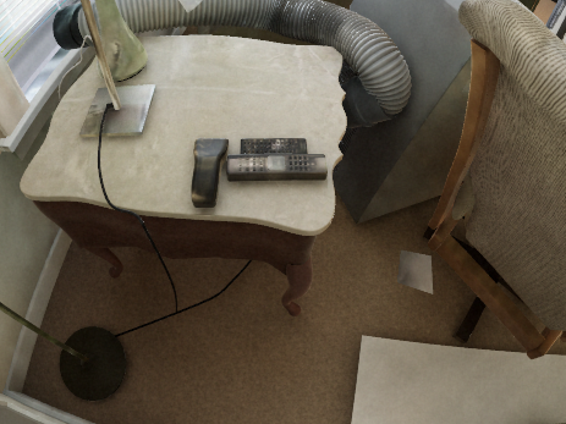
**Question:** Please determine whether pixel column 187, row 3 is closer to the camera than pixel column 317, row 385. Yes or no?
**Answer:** yes

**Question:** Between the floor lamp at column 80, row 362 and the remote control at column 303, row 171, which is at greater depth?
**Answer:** the floor lamp

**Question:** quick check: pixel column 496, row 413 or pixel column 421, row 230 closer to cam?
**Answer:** pixel column 496, row 413

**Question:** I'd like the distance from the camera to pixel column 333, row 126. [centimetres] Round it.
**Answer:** 80 centimeters

